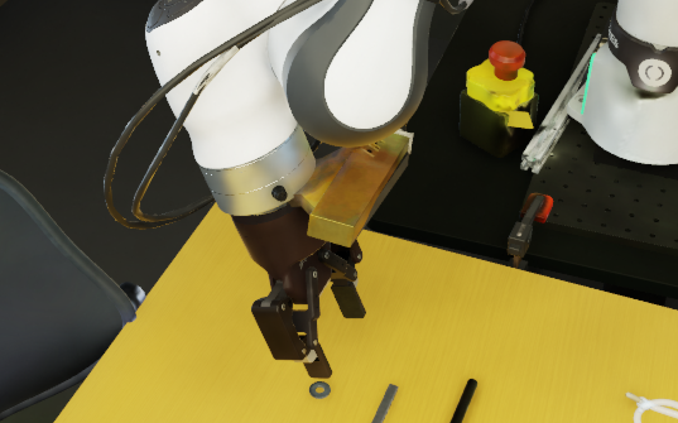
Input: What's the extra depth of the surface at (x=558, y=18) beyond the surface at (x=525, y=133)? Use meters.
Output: Estimated 0.21 m.
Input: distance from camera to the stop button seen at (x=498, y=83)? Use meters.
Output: It's about 1.32 m away.
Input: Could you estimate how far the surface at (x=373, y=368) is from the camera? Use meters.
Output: Depth: 1.13 m.
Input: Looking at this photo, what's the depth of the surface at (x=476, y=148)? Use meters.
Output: Its depth is about 1.37 m.
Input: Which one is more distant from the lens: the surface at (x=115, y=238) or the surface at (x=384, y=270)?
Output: The surface at (x=115, y=238) is farther.
